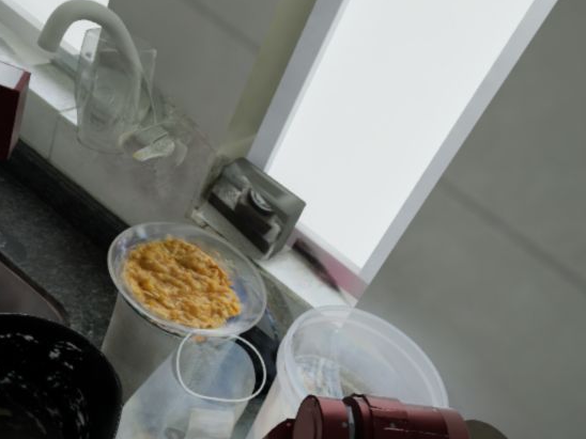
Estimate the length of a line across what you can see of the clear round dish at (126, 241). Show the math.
Real size ≈ 22.6 cm
Edges: (111, 245), (265, 311)
Apparent size = √((265 − 111)² + (311 − 245)²) = 168 px
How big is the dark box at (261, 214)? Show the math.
Real size ≈ 14.4 cm
Edges: (216, 181), (289, 235)
Apparent size = √((289 − 216)² + (235 − 181)²) = 91 px
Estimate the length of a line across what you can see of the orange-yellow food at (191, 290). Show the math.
Real size ≈ 16.4 cm
Edges: (134, 249), (231, 320)
Apparent size = √((231 − 134)² + (320 − 249)²) = 120 px
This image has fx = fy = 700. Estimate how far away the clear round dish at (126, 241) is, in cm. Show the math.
Depth = focal length × real size / apparent size = 700 × 22.6 / 168 = 94.2 cm
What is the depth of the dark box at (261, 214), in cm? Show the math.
Depth = focal length × real size / apparent size = 700 × 14.4 / 91 = 110.8 cm
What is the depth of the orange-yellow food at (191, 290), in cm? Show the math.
Depth = focal length × real size / apparent size = 700 × 16.4 / 120 = 95.7 cm
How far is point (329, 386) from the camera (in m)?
1.013
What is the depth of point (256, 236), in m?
1.112
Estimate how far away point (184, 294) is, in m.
0.947
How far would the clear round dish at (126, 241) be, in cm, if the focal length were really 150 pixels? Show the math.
Depth = focal length × real size / apparent size = 150 × 22.6 / 168 = 20.2 cm
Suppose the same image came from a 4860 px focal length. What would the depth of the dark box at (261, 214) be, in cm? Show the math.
Depth = focal length × real size / apparent size = 4860 × 14.4 / 91 = 769.1 cm
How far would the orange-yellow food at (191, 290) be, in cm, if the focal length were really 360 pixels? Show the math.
Depth = focal length × real size / apparent size = 360 × 16.4 / 120 = 49.2 cm
